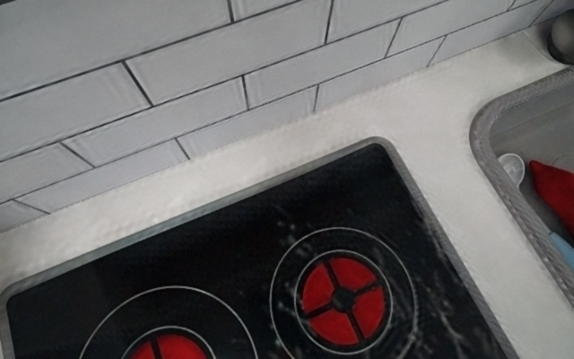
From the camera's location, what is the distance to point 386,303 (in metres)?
0.214

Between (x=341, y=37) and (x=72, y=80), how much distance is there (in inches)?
5.30

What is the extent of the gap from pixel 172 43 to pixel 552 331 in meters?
0.270

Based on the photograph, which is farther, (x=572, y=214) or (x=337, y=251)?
(x=572, y=214)

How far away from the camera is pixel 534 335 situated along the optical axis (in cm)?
21.3

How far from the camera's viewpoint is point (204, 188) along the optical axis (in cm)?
24.1

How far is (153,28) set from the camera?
0.136m

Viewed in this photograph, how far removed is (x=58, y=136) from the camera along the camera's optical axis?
0.554 ft

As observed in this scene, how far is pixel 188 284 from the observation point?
0.216 meters

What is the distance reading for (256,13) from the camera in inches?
5.94

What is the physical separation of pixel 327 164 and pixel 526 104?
0.167 metres

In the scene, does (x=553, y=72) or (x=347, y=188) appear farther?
(x=553, y=72)

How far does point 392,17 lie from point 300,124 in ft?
0.308

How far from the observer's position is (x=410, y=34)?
220 mm

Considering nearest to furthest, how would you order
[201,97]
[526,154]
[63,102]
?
[63,102], [201,97], [526,154]

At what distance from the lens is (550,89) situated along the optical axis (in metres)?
0.264

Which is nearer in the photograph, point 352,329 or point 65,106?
point 65,106

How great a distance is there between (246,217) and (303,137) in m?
0.073

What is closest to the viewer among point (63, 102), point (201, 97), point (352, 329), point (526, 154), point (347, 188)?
point (63, 102)

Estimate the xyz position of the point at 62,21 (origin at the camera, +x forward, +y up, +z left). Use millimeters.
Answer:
(118, 54, 77)

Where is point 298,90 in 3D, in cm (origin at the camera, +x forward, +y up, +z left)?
(22.4, 5.8, -0.7)

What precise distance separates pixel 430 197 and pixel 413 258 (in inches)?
1.82

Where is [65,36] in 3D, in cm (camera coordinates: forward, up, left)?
(12.3, 5.1, 7.9)
